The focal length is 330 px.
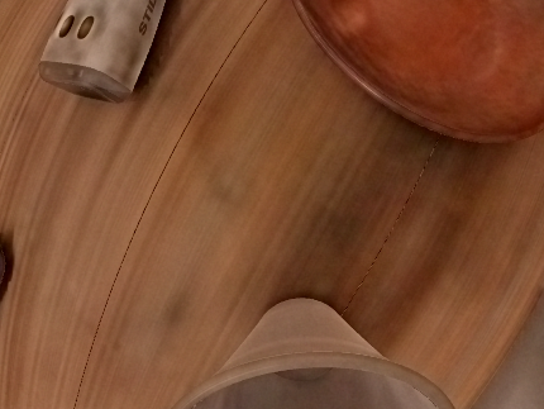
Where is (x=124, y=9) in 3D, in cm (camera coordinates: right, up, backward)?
(-8.5, 11.4, -15.7)

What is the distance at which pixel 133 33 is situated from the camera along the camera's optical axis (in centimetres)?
17.2

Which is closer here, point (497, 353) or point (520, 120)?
point (520, 120)

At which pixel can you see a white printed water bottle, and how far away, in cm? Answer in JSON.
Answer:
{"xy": [104, 1], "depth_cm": 15.2}

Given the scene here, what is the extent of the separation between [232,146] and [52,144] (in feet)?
0.47

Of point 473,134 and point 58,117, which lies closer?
point 473,134

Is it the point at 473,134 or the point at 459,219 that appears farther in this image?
the point at 459,219

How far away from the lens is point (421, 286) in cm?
20.2

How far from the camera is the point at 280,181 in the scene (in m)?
0.21

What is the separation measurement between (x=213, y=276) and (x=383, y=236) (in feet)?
0.37

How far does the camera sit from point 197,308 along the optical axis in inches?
8.27

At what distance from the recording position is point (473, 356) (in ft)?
0.66

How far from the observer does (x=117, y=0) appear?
6.03 inches

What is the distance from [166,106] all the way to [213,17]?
2.83 inches

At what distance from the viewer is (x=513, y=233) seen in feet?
0.65

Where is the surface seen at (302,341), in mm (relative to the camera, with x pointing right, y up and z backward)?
(10, -44, -101)

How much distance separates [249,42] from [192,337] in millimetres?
203

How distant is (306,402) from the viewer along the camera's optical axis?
180 mm
